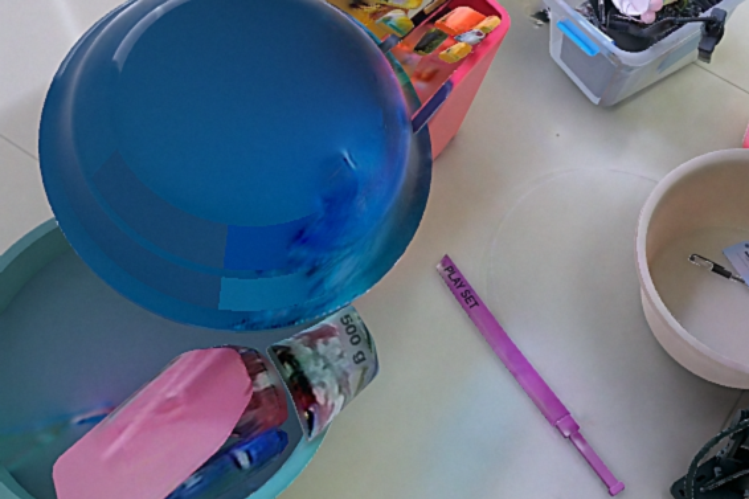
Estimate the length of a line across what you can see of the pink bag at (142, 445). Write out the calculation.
Real span ≈ 12.1 cm
Edge pixels: (111, 411), (178, 485)
Span in the image = √((178 - 111)² + (485 - 411)²) = 100 px
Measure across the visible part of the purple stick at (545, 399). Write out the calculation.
Real span ≈ 42.4 cm
Edge pixels: (439, 263), (618, 493)
Span in the image = √((618 - 439)² + (493 - 263)²) = 291 px
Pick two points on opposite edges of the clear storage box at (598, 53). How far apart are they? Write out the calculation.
Real span ≈ 22.1 cm
Edge pixels: (550, 44), (677, 69)
Span in the image = √((677 - 550)² + (69 - 44)²) = 129 px
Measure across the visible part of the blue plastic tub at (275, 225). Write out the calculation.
Real span ≈ 48.8 cm
Edge pixels: (39, 166), (432, 166)
Span in the image = 432 - 39 = 393 px
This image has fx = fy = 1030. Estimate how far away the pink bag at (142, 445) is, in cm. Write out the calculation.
Depth = focal length · real span / span in the image = 1030 · 12.1 / 100 = 124.6 cm
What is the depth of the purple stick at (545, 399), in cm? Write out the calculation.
Depth = focal length · real span / span in the image = 1030 · 42.4 / 291 = 150.1 cm
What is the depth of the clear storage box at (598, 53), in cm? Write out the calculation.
Depth = focal length · real span / span in the image = 1030 · 22.1 / 129 = 176.5 cm
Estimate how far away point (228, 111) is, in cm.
117.6
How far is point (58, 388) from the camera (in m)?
1.264
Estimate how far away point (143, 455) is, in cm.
117.0
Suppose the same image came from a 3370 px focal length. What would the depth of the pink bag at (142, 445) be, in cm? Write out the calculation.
Depth = focal length · real span / span in the image = 3370 · 12.1 / 100 = 407.8 cm
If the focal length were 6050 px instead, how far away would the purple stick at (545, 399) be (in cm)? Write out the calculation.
Depth = focal length · real span / span in the image = 6050 · 42.4 / 291 = 881.5 cm
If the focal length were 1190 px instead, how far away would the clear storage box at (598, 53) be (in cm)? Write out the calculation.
Depth = focal length · real span / span in the image = 1190 · 22.1 / 129 = 203.9 cm
